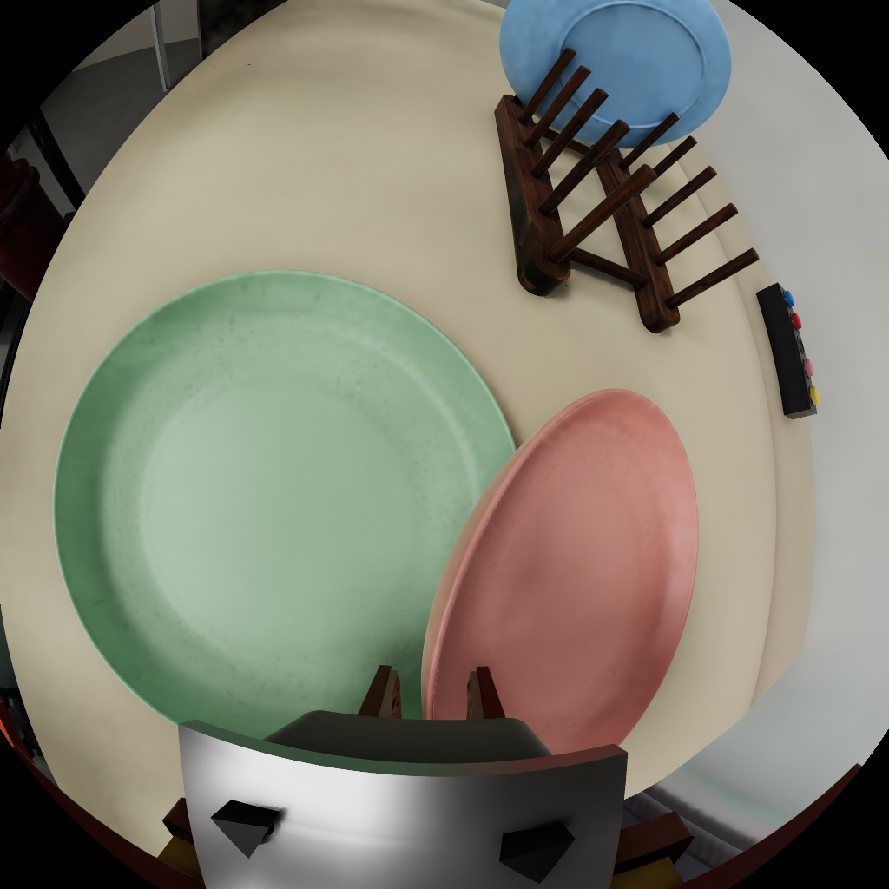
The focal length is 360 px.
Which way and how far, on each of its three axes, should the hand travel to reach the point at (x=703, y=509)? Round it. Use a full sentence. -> For the jaws to reach the point at (x=703, y=509), they need to travel 19 centimetres to the right, 3 centimetres up and 12 centimetres forward.
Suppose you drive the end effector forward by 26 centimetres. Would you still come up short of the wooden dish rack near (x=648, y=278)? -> No
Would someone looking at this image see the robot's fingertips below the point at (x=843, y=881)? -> No.
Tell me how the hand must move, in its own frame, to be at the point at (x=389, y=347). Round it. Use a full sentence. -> Your fingertips get to the point at (x=389, y=347) if you move the hand 2 centimetres to the left, 12 centimetres up and 5 centimetres forward.
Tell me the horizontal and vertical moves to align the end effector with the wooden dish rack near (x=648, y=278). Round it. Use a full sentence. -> Depth aside, aligning with the wooden dish rack near (x=648, y=278) needs a move of 15 centimetres to the right and 20 centimetres up.
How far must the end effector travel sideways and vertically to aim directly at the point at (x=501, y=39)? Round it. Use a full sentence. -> To line the gripper up with the point at (x=501, y=39), it should move 4 centimetres to the right and 37 centimetres up.
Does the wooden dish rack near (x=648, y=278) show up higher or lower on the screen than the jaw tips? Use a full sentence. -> In the picture, the wooden dish rack near (x=648, y=278) appears higher than the jaw tips.
